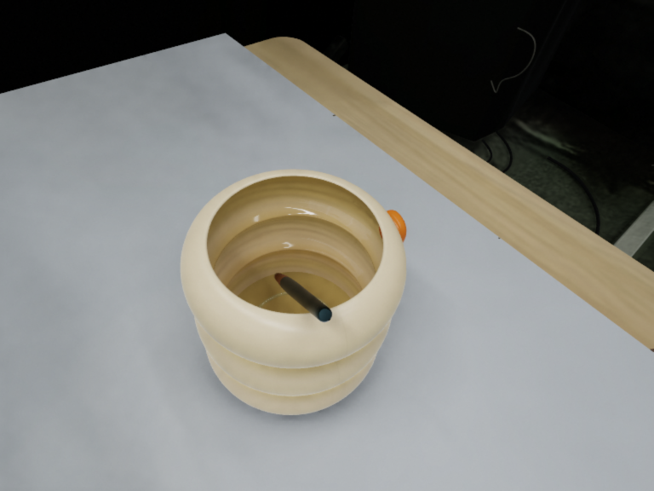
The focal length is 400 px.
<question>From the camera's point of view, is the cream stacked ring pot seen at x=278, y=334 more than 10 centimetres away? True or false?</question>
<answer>True.</answer>
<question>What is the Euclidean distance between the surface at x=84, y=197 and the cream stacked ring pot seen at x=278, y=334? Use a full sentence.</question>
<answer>The segment joining the surface at x=84, y=197 and the cream stacked ring pot seen at x=278, y=334 has a length of 24.2 centimetres.</answer>
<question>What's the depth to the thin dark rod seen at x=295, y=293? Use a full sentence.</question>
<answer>From the lens, the thin dark rod seen at x=295, y=293 is about 17.0 centimetres away.</answer>
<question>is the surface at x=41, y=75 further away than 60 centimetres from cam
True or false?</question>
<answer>True.</answer>
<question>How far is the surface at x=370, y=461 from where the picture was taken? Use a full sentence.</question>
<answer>As far as I can tell, the surface at x=370, y=461 is 20.9 centimetres from the camera.</answer>
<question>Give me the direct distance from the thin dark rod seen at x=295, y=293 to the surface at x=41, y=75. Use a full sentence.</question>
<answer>The 3D distance between the thin dark rod seen at x=295, y=293 and the surface at x=41, y=75 comes to 125.5 centimetres.</answer>
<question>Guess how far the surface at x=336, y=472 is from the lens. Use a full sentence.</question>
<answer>The camera's distance to the surface at x=336, y=472 comes out to 20.4 centimetres.</answer>
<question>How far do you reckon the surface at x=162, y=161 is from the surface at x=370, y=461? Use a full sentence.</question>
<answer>The direct distance between the surface at x=162, y=161 and the surface at x=370, y=461 works out to 27.9 centimetres.</answer>
